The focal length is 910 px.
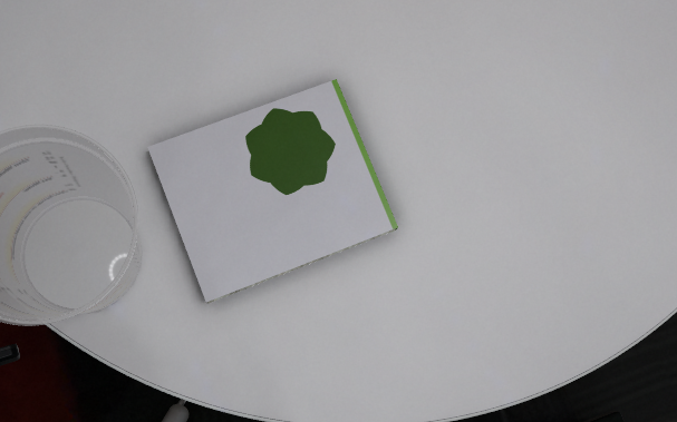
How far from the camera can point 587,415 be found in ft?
4.162

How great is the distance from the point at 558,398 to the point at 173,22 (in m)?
0.906

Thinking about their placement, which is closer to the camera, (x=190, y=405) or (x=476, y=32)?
(x=476, y=32)

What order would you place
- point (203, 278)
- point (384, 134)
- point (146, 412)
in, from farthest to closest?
point (146, 412)
point (384, 134)
point (203, 278)

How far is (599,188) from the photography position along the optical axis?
55.5 centimetres

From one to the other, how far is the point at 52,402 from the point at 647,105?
92.1cm

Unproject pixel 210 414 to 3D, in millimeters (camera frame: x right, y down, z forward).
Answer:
(-172, 274, 1228)

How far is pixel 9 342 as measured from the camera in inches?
48.15

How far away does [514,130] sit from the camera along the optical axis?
1.829 ft

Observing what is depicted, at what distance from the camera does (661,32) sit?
0.577 metres

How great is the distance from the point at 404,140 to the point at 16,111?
231 mm

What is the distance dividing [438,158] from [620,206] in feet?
0.378

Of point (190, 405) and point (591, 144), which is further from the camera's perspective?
point (190, 405)

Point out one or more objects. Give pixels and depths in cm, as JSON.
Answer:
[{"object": "small book", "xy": [271, 200], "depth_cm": 52.6}]

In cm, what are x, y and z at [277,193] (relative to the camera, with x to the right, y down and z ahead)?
(-3.6, -1.0, 52.7)

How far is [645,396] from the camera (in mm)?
1280

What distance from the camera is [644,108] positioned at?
1.861ft

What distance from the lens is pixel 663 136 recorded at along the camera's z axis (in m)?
0.565
